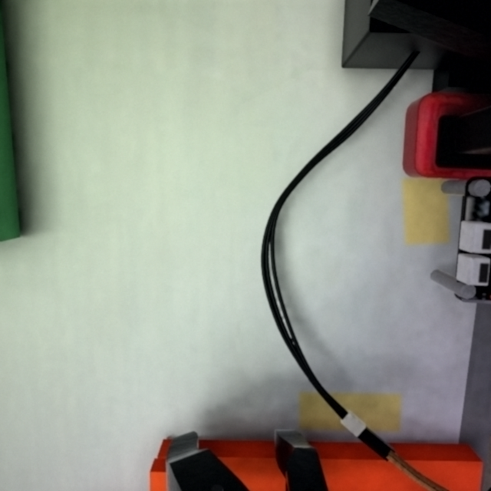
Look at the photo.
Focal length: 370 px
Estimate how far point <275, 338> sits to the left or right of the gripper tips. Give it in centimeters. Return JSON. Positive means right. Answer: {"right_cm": 1.5}
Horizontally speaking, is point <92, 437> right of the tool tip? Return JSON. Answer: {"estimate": false}
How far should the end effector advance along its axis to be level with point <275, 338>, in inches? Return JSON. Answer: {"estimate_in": 0.2}
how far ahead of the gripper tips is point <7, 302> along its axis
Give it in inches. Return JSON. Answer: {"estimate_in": 0.3}
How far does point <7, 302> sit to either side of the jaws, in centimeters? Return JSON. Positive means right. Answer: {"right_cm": -9.4}
